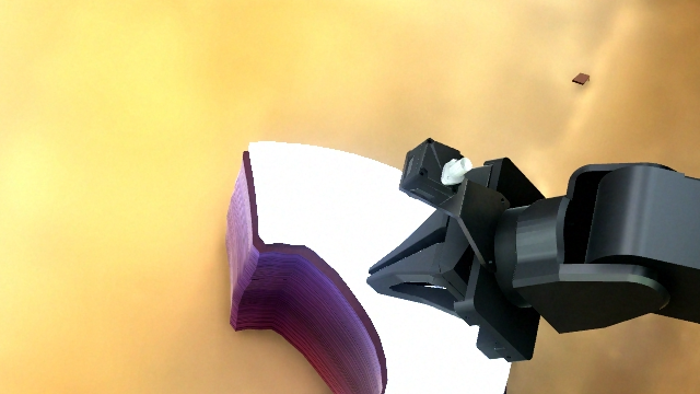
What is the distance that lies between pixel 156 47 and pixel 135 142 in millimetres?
78

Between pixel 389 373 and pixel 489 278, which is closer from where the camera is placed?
pixel 489 278

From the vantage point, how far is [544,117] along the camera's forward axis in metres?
1.48

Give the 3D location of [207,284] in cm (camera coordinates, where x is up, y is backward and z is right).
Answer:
(-5.7, -138.4, -9.3)

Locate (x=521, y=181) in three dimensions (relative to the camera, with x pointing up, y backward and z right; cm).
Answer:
(0.9, -121.8, 9.9)

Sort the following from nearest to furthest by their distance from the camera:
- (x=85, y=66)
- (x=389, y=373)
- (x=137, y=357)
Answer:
1. (x=389, y=373)
2. (x=137, y=357)
3. (x=85, y=66)

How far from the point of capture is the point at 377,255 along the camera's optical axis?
50.65 inches

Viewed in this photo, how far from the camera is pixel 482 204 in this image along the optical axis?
117.5cm

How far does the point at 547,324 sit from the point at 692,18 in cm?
27.8

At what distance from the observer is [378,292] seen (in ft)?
4.13

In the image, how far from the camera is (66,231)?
1.39m

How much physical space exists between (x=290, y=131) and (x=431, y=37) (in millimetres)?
130

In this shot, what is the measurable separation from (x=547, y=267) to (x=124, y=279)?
346mm

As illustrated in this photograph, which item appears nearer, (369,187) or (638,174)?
(638,174)

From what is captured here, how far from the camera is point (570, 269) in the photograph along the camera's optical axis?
1.14 metres

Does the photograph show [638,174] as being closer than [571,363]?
Yes

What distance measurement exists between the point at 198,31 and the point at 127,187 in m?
0.14

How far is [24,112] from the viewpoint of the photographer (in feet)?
4.69

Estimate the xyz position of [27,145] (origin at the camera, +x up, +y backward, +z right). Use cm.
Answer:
(3.5, -141.8, -21.6)

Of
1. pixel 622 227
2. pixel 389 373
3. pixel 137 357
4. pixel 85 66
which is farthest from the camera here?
pixel 85 66

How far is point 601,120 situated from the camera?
1480 millimetres

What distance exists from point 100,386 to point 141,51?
0.830 feet

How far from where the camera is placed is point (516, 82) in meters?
1.49
